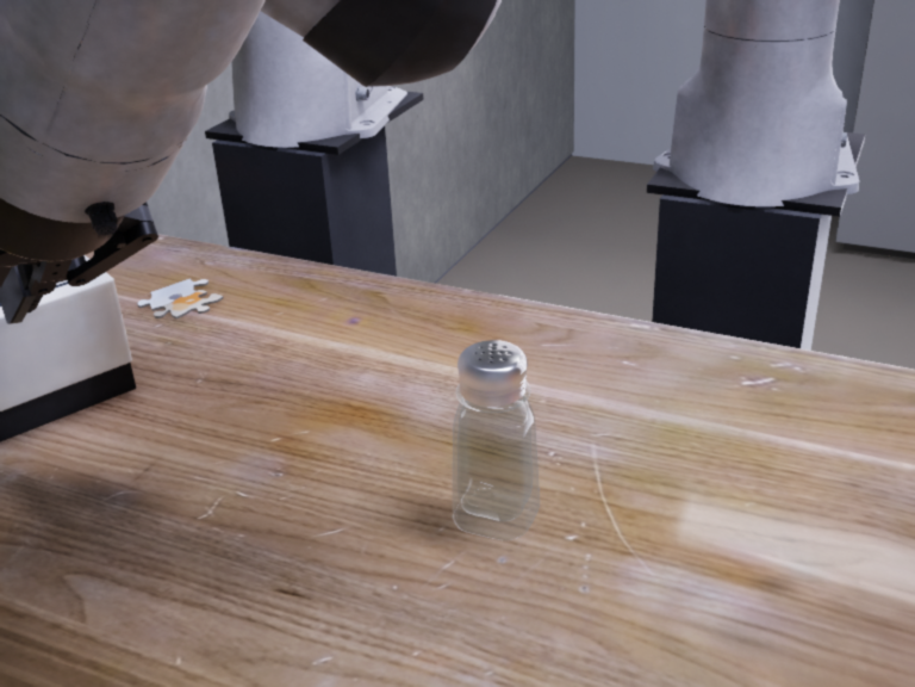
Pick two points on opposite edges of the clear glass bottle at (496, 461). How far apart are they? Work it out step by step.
True size ≈ 4.4 cm
Opposite edges: (452, 461), (537, 461)
Size in the image = 537 - 452 = 85 px
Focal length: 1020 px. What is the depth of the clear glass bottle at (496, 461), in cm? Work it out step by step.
Depth = focal length * true size / size in the image = 1020 * 4.4 / 85 = 52.8 cm
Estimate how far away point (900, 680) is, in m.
0.443
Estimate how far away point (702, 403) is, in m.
0.634
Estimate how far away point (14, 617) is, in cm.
49.8
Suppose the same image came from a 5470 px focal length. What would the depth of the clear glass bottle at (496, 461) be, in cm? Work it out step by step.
Depth = focal length * true size / size in the image = 5470 * 4.4 / 85 = 283.2 cm
